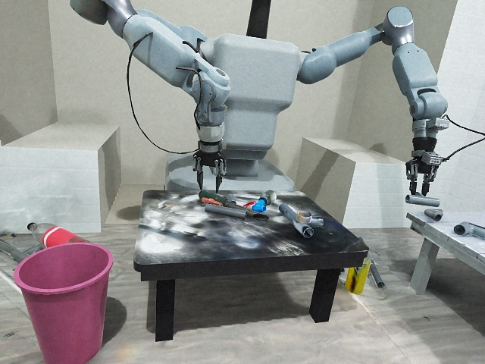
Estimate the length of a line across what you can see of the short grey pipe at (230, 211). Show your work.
Real size ≈ 12.6 cm
Opposite edges: (205, 207), (246, 215)
Apparent size = √((246 − 205)² + (215 − 207)²) = 42 px
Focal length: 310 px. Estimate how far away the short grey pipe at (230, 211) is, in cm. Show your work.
Depth = focal length × real size / apparent size = 310 × 12.6 / 42 = 93.0 cm
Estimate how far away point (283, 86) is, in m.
1.07
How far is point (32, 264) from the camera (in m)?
0.70
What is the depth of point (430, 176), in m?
0.97
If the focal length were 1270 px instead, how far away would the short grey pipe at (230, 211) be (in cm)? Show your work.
Depth = focal length × real size / apparent size = 1270 × 12.6 / 42 = 381.0 cm
